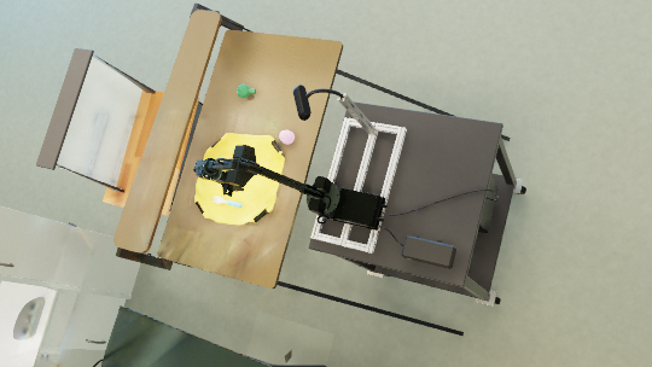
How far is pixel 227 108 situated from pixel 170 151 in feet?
0.823

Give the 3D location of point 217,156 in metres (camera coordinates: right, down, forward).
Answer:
(-0.353, -0.089, 2.183)

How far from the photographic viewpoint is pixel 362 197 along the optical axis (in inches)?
74.05

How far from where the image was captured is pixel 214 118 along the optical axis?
2227 mm

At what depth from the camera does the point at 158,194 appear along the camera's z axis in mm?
2075

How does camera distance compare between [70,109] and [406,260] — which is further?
[70,109]

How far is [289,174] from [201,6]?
653 mm

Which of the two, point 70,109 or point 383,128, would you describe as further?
point 70,109

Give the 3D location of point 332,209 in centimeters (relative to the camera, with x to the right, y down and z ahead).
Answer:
(1.9, 7.2, 186.5)

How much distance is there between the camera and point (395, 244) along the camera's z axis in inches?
75.11

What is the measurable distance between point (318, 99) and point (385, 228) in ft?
1.626

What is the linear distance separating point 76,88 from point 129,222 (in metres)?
0.472

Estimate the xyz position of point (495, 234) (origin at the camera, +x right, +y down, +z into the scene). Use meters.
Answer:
(0.600, 0.182, 2.385)

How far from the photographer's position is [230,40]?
2283 mm

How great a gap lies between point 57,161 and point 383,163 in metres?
1.031

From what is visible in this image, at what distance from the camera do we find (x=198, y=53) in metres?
2.155

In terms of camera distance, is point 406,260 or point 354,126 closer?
point 406,260

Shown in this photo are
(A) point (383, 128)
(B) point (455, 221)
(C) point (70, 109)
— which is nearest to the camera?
(B) point (455, 221)

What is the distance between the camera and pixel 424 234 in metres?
1.886

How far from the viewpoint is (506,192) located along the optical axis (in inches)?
94.81

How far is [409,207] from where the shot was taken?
6.301 feet

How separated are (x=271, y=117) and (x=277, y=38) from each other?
277mm

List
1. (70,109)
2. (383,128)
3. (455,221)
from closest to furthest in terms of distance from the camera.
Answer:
(455,221)
(383,128)
(70,109)
